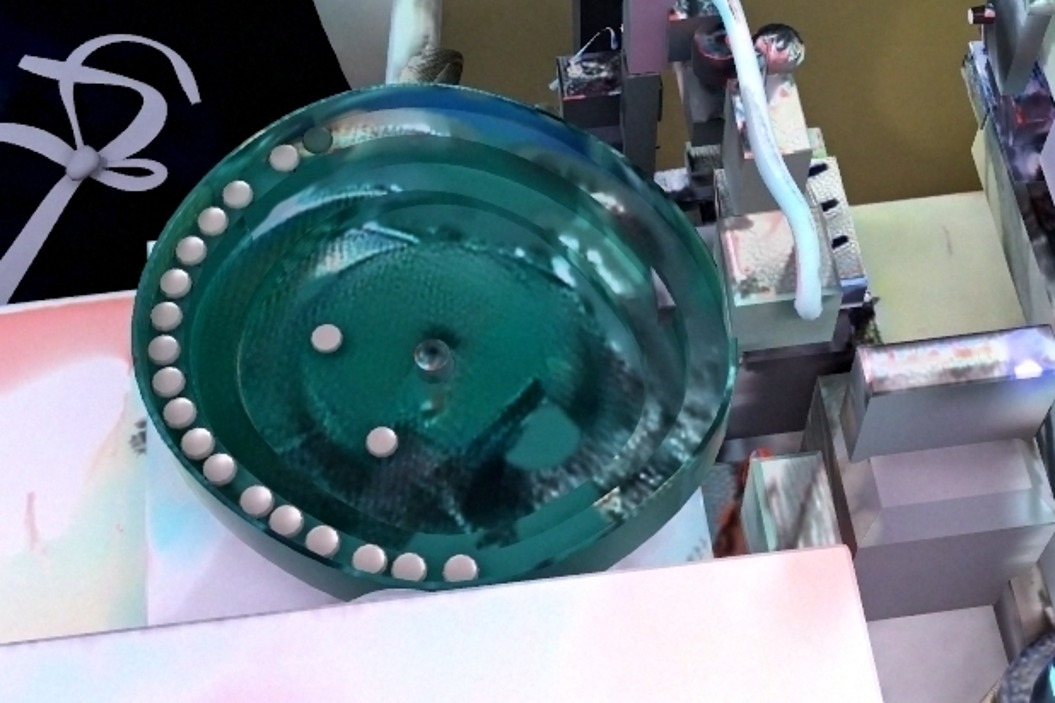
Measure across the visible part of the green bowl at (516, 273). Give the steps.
Physical span ≈ 29.2 cm
Edges: (135, 370), (723, 301)
Span in pixels = √((723 - 135)² + (370 - 301)²) = 592 px
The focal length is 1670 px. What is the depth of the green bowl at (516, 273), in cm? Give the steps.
Depth = focal length · physical span / span in pixels = 1670 · 29.2 / 592 = 82.4 cm
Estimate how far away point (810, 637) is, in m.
0.55
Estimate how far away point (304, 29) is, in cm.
157.1
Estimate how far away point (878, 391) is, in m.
0.80
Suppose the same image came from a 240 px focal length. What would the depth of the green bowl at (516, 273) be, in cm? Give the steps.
Depth = focal length · physical span / span in pixels = 240 · 29.2 / 592 = 11.8 cm
